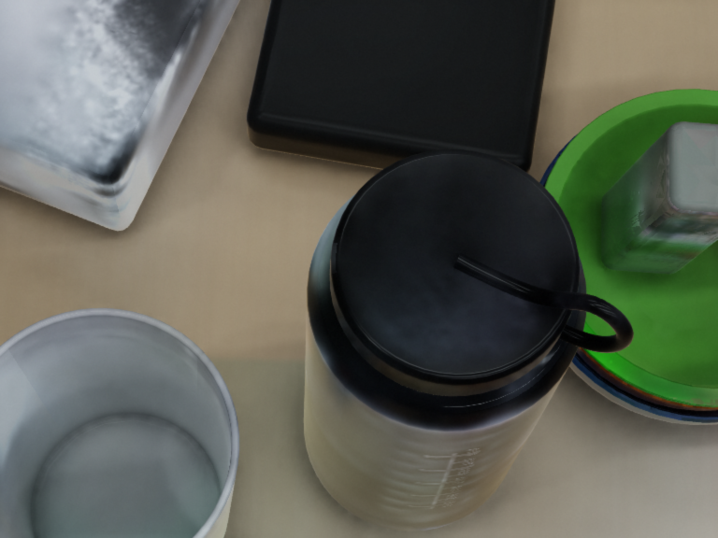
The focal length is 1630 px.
The depth of the greyish white block at 678,215 is 61 cm.
The range from the camera to the point at 26,184 is 69 cm.
The point at 242,465 lies at roughly 68 cm from the camera.
